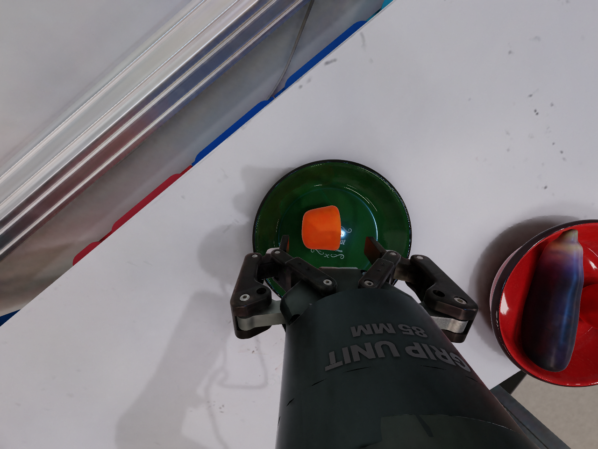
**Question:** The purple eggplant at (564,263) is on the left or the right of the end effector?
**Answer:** right

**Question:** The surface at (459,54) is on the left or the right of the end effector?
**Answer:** right

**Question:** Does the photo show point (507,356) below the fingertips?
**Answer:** yes

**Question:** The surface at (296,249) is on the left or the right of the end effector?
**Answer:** left

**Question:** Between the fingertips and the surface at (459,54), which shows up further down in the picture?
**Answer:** the fingertips

